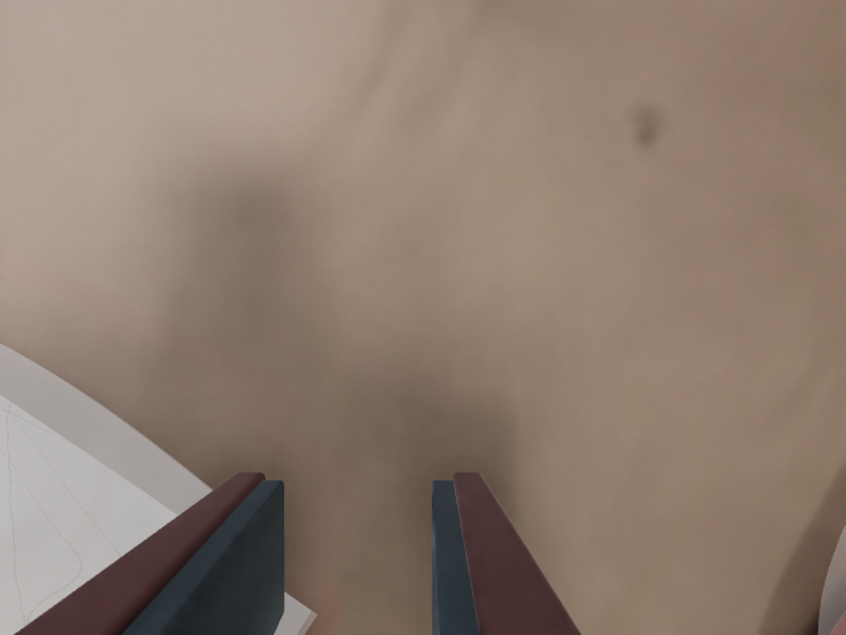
1. How far to the side of the end effector does the spot at pixel (139,431) lie?
Left 45mm
2. how far ahead along the gripper direction is the spot at pixel (312,121)
About 34mm
3. Operator question: how far should I jog the arm left/right and up/down to center on the spot at pixel (72,294)?
Left 58mm, up 37mm
4. Would moving the gripper 81mm in its pointing direction leave it still before the spot at pixel (72,294)? Write 1 for yes and 0 for no.
0
5. Please state the horizontal and vertical adjustment that aligns the gripper's axis with the spot at pixel (312,121).
Left 12mm, up 70mm
